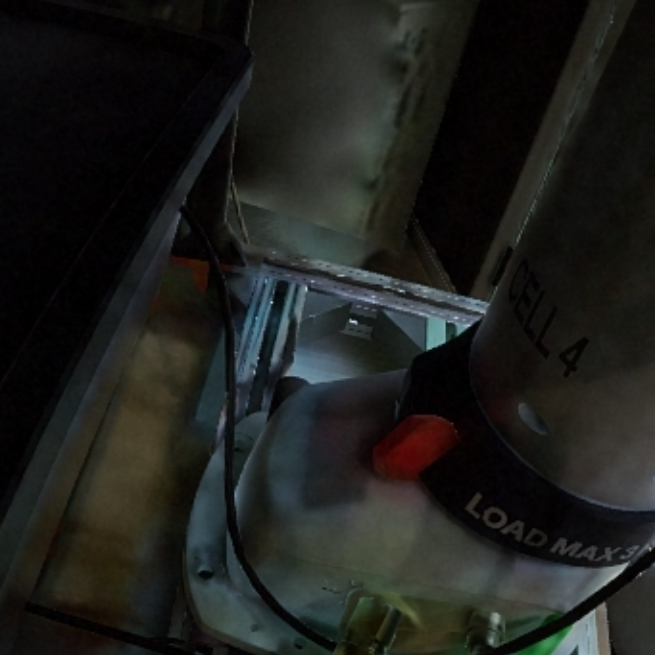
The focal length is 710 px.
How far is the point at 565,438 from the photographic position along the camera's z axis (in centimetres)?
22.4

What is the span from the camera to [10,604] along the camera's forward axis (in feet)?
0.917

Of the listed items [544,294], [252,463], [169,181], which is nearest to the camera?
[544,294]

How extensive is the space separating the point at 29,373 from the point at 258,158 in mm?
1728

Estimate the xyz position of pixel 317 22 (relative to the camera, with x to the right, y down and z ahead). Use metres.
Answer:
(-0.027, -0.723, 1.584)

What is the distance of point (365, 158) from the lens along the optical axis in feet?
5.834

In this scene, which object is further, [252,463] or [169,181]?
[252,463]

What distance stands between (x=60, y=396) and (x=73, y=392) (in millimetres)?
12

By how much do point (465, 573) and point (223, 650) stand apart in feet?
0.429

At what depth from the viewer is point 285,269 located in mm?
540

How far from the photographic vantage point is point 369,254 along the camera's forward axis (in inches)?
74.33

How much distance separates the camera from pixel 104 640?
340mm

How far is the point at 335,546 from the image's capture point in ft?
0.908

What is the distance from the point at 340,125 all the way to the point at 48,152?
150.7 cm

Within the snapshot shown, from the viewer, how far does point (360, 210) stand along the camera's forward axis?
1876 mm

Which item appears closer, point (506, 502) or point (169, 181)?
point (506, 502)

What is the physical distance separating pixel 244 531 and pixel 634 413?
0.580 feet

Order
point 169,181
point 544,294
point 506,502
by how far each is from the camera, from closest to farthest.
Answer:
point 544,294 → point 506,502 → point 169,181

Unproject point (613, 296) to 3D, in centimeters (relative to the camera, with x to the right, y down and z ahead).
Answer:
(8.0, -0.9, 18.8)

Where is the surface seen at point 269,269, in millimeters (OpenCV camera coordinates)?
(-44, -44, 536)

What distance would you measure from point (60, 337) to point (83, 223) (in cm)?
8.0

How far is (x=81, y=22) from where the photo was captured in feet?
1.341
